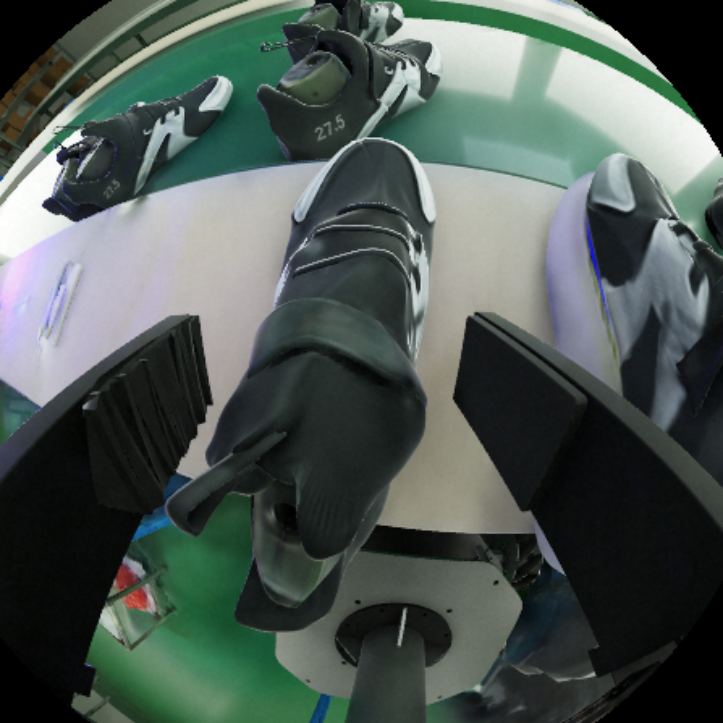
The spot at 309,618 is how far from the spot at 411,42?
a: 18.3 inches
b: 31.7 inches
a
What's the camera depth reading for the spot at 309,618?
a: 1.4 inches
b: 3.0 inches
b
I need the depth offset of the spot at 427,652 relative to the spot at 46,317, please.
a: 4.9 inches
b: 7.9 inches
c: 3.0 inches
b
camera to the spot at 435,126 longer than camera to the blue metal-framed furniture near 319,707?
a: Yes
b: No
b
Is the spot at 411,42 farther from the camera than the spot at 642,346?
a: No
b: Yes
b
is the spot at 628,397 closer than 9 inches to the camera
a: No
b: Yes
b
